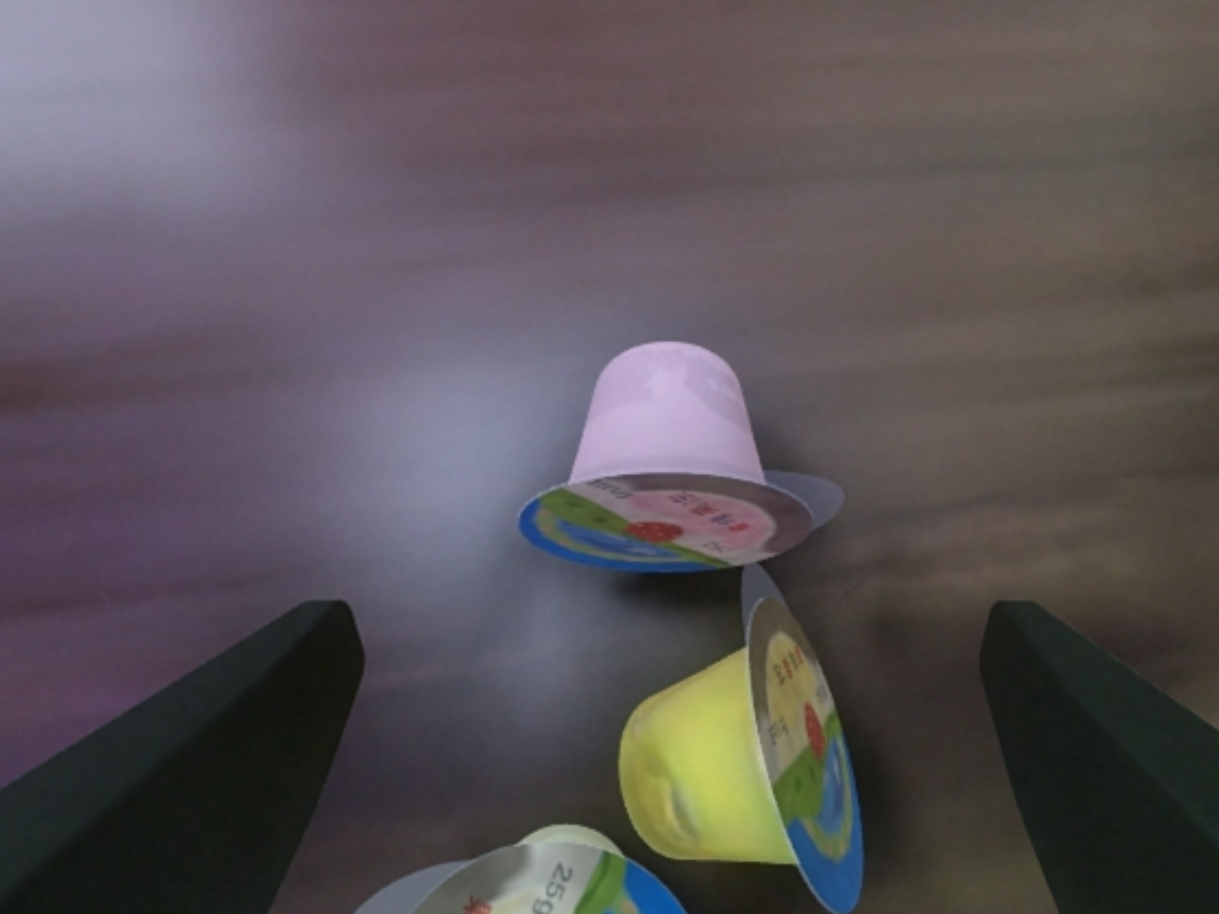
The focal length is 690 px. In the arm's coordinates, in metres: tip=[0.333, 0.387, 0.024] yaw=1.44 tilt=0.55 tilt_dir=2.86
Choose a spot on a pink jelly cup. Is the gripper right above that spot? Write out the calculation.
Pink jelly cup: pixel (660, 438)
Spot straight below the gripper: (657, 569)
Error right in the image ≈ 0.000 m
Error up in the image ≈ 0.024 m
Image right, in the arm's axes = (cos(yaw), sin(yaw)) = (cos(1.44), sin(1.44)) = (0.130, 0.991)
Image up, in the arm's axes = (-sin(yaw), cos(yaw)) = (-0.991, 0.130)
Move = error right × image right + error up × image up = 0.000 × (0.130, 0.991) + 0.024 × (-0.991, 0.130) = (-0.024, 0.003) m
Goal = tip + move = (0.333, 0.387) + (-0.024, 0.003) = (0.309, 0.390) m
Length of the move = √((-0.024)² + 0.003²) = 0.024 m
Lined up (within 0.02 m)? 0.024 ≥ 0.02, so no
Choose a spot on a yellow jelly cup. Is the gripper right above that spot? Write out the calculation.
Yellow jelly cup: pixel (765, 758)
Spot straight below the gripper: (657, 569)
Error right in the image ≈ 0.015 m
Error up in the image ≈ -0.021 m
Image right, in the arm's axes = (cos(yaw), sin(yaw)) = (cos(1.44), sin(1.44)) = (0.130, 0.991)
Image up, in the arm's axes = (-sin(yaw), cos(yaw)) = (-0.991, 0.130)
Move = error right × image right + error up × image up = 0.015 × (0.130, 0.991) + (-0.021) × (-0.991, 0.130) = (0.023, 0.012) m
Goal = tip + move = (0.333, 0.387) + (0.023, 0.012) = (0.356, 0.399) m
Length of the move = √(0.023² + 0.012²) = 0.026 m
Lined up (within 0.02 m)? 0.026 ≥ 0.02, so no
